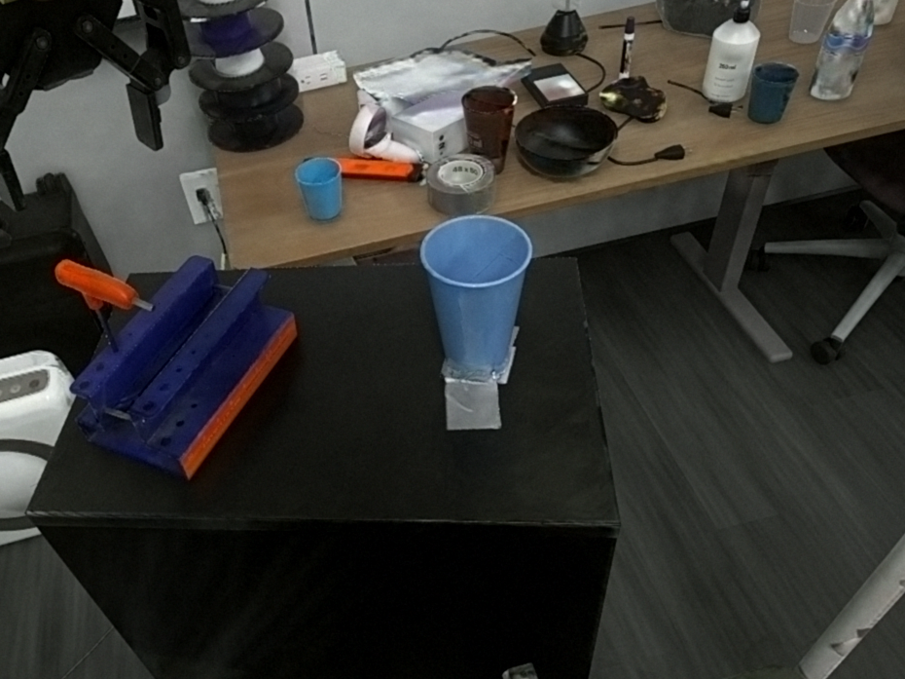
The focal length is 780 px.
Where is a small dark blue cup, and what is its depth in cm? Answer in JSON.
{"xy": [764, 97], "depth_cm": 132.6}
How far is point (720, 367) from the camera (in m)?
1.909
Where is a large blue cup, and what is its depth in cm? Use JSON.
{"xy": [478, 321], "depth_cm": 64.6}
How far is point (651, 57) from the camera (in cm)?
157.1
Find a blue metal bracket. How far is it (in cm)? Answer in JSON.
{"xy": [172, 381], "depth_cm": 65.2}
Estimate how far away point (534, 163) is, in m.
1.302
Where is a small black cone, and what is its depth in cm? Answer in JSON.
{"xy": [566, 32], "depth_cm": 158.9}
